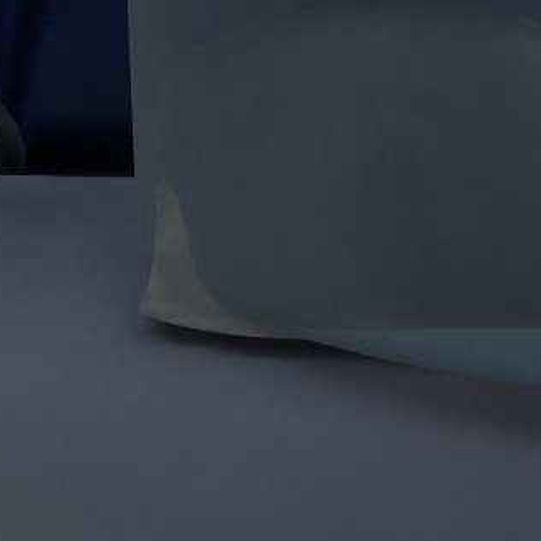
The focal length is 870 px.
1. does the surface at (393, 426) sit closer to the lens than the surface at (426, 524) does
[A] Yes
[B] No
[B] No
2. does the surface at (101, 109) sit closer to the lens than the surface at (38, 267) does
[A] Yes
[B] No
[B] No
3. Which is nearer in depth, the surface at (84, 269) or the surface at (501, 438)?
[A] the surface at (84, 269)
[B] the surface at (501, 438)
[B] the surface at (501, 438)
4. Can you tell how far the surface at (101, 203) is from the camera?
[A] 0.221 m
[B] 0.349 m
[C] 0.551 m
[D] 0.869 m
[A] 0.221 m
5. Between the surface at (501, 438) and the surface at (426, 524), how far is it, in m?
0.023 m
